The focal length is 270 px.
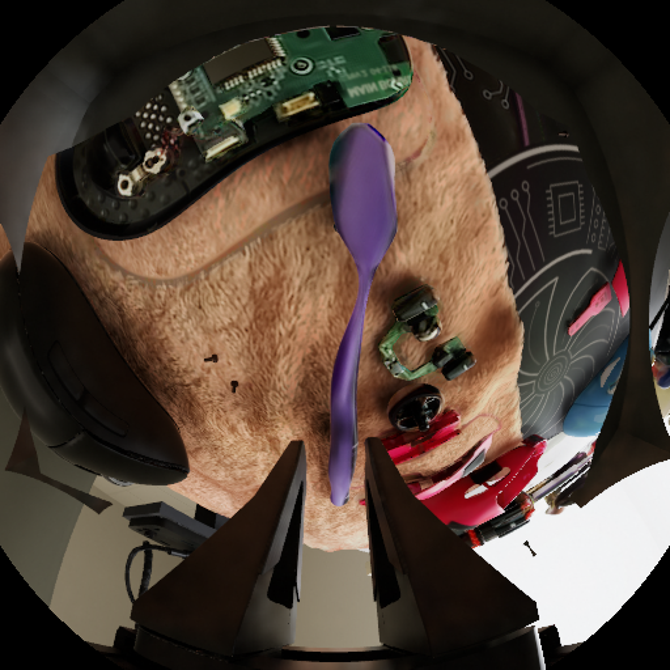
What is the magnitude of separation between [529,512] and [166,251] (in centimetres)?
32.9

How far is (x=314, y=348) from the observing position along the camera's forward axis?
0.092 meters

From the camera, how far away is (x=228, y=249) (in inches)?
2.90

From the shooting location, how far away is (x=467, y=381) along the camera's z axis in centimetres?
10.2

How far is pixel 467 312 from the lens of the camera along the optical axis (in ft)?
0.298

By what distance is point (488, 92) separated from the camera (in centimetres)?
5.5

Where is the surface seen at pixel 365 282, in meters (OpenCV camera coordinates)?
(0.008, -0.013, 0.067)

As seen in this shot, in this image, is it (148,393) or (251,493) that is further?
(251,493)

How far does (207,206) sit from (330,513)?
0.629ft

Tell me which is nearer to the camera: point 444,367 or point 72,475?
point 444,367

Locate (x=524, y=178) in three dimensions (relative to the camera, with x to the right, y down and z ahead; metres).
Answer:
(0.070, -0.058, 0.072)

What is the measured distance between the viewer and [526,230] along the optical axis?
0.271 feet

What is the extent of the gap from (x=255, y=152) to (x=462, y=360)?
0.096 metres

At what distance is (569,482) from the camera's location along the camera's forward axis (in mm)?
222

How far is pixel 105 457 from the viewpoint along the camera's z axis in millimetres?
61

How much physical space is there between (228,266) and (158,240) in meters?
0.025

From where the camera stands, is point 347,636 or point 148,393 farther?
point 347,636
